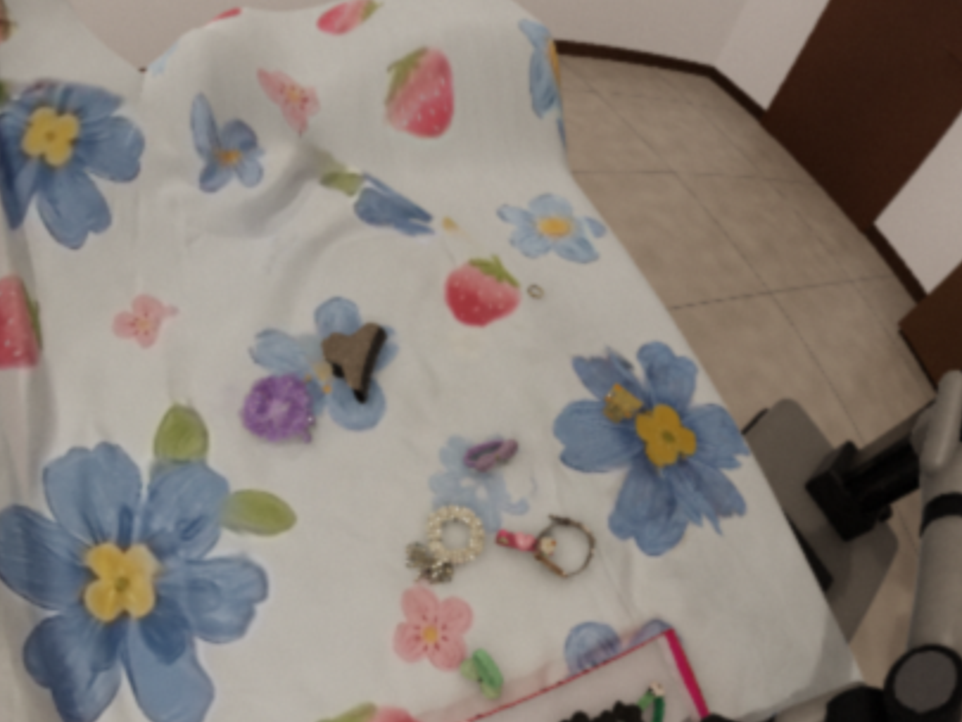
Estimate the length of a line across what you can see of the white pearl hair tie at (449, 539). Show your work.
Real span ~ 7.9 cm
Edge pixels: (418, 570), (475, 514)
Span in pixels = sqrt((475 - 418)**2 + (570 - 514)**2) = 80 px
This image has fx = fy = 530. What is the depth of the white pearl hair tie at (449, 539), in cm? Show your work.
Distance = focal length * real span / span in pixels = 530 * 7.9 / 80 = 52.3 cm
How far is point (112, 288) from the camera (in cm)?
53.7
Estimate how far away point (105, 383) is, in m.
0.486
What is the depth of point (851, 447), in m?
0.882
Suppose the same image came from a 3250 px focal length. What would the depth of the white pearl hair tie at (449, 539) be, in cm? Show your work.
Distance = focal length * real span / span in pixels = 3250 * 7.9 / 80 = 320.9 cm
